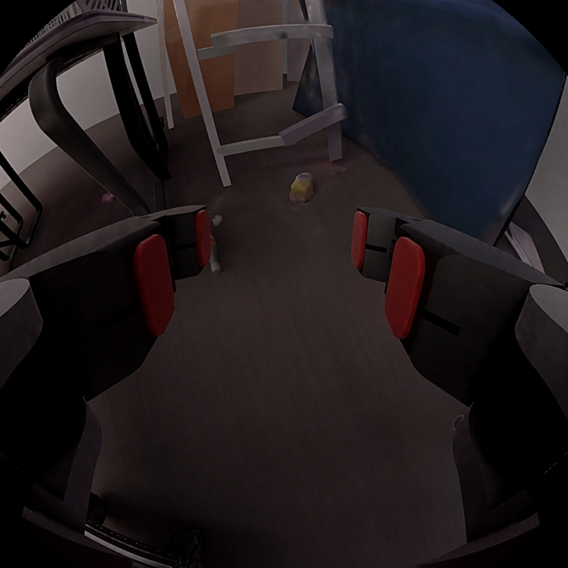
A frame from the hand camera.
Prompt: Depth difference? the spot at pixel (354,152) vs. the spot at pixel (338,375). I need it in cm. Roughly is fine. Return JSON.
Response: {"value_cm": 43}

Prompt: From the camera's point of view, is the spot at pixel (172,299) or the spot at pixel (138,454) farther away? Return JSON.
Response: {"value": "spot at pixel (138,454)"}

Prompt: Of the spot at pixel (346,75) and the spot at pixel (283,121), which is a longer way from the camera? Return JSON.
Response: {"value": "spot at pixel (283,121)"}

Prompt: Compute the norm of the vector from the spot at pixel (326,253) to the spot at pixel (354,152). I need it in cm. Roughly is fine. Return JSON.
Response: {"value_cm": 64}

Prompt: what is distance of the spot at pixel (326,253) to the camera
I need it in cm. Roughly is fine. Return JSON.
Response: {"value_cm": 76}

